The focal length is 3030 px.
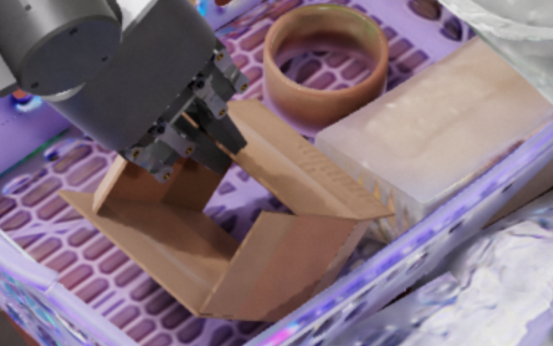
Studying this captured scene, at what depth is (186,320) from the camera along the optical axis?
196.5 cm

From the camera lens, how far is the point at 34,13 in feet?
4.875

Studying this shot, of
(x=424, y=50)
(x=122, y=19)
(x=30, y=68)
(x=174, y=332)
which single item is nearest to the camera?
(x=30, y=68)

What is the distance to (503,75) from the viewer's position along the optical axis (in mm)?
2010

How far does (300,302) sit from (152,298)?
4.44 inches

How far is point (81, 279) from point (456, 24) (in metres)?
0.337

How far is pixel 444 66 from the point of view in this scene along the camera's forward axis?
6.624ft

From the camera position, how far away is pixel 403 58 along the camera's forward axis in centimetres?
211.5

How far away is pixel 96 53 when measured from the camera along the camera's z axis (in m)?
1.514

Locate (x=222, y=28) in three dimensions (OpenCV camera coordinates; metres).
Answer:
(-0.038, -0.101, 2.129)

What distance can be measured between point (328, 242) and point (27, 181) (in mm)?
247

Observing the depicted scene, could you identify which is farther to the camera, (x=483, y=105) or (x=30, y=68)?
(x=483, y=105)

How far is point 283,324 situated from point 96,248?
0.785 feet

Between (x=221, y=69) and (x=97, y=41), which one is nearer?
(x=97, y=41)

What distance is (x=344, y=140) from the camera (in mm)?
1985

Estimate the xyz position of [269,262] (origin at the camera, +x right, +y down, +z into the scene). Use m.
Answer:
(-0.004, 0.055, 1.856)

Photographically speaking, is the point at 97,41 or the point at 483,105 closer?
the point at 97,41

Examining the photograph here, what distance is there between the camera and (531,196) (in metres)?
2.028

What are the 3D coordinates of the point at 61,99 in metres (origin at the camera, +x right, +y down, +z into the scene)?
(-0.118, -0.040, 1.661)

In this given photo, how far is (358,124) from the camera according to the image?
1.992 m

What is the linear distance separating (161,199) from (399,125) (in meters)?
0.163

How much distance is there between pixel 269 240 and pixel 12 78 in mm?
374

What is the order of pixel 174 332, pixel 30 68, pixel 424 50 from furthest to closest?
1. pixel 424 50
2. pixel 174 332
3. pixel 30 68
